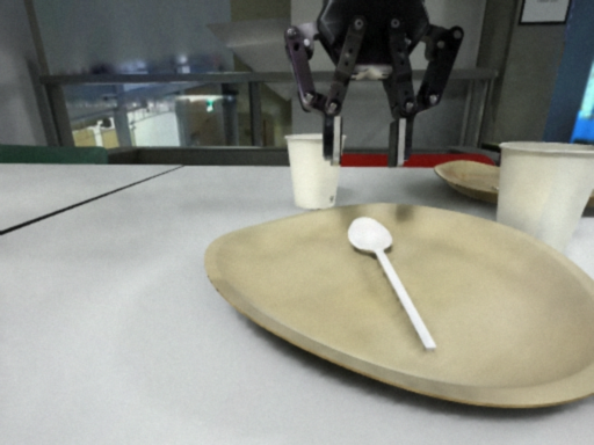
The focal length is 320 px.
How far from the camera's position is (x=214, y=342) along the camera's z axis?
0.172 metres

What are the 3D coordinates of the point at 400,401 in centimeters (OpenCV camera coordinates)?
(4.5, 7.7, 13.7)

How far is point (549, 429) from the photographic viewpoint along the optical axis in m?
0.124

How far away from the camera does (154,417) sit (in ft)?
0.426

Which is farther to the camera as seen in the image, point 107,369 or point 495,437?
point 107,369

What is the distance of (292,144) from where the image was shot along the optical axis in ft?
1.269

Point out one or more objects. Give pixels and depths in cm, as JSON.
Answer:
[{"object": "white plastic spoon", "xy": [362, 232], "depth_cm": 29.9}]

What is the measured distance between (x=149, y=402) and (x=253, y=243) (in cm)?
15.0

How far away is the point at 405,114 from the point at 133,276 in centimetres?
24.2

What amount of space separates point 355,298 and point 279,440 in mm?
102

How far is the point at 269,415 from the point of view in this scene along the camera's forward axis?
5.14 inches

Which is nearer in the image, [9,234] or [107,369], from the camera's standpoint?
[107,369]

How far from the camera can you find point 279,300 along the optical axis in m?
0.195

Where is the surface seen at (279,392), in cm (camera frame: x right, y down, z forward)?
(-0.8, 7.6, 14.1)

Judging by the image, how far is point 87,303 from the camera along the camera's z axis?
0.209 metres

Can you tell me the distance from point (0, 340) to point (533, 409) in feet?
0.873

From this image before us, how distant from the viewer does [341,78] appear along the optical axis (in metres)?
0.235

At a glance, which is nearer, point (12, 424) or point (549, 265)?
point (12, 424)
